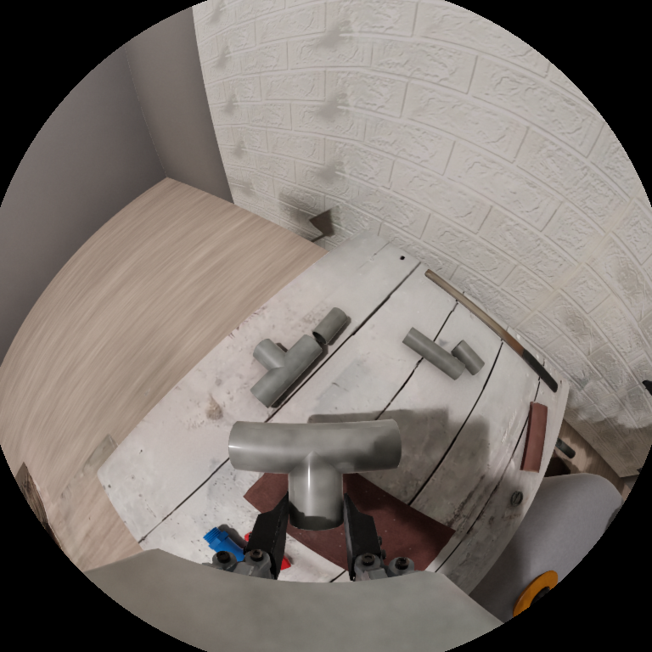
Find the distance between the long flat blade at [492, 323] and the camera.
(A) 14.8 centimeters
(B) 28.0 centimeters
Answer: B
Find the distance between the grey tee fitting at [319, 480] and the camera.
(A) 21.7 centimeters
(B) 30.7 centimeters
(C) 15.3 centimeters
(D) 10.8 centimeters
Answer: D
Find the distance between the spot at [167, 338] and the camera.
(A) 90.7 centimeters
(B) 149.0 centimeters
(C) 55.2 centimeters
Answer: C
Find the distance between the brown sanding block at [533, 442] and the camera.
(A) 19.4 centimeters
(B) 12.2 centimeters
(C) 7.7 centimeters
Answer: A
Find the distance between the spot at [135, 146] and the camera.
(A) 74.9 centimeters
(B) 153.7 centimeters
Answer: A
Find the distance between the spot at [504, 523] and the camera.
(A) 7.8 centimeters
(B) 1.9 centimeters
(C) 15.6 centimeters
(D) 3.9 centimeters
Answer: C
